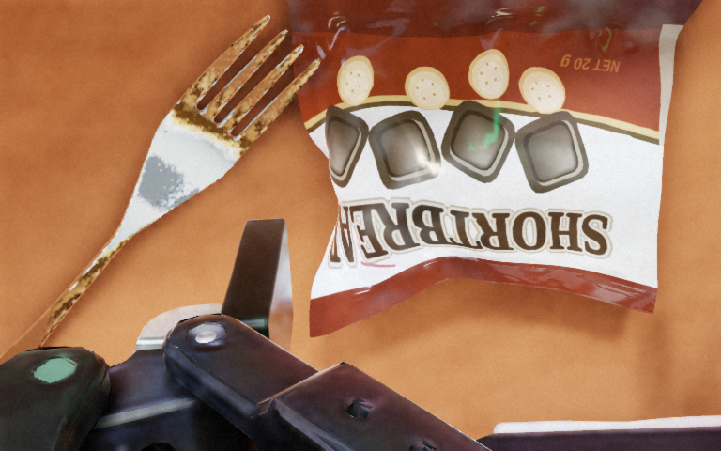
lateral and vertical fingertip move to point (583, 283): Right: 0.026 m and down: 0.030 m.
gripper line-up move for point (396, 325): Left: 0.018 m and down: 0.063 m.
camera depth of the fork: 0.233 m.
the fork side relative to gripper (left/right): Left.
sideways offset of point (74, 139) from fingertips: Left: 0.106 m.
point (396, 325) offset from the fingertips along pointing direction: 0.069 m.
